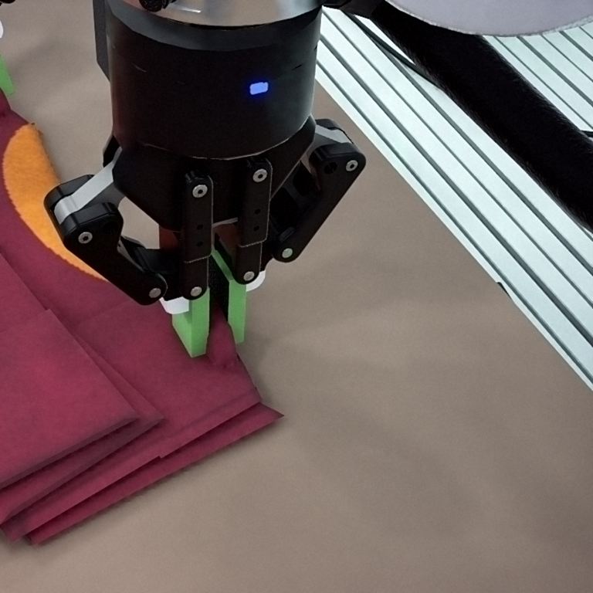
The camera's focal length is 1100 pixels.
Q: If I'm looking through this camera, how far away is point (474, 137)? Roughly is fine.
A: approximately 83 cm
Q: Estimate how far from the lens point (354, 283) is. Roughly is fine.
A: approximately 54 cm
Q: Q: distance between point (354, 283) and point (395, 110)? Roughly is fine.
A: approximately 34 cm
Q: What's the z-distance of point (395, 110) from the camera? Roughly is fine.
A: approximately 85 cm
Q: Along the viewing direction, how far away is point (97, 137)? Roughly is fine.
A: approximately 61 cm
Q: Need the farther of point (76, 386) and point (431, 295) from the camera.
A: point (431, 295)
Q: Camera-to-point (473, 347) range? Roughly is fine.
A: approximately 52 cm
Q: Find the distance between point (97, 137) and point (76, 386). Roughly is fine.
A: approximately 20 cm
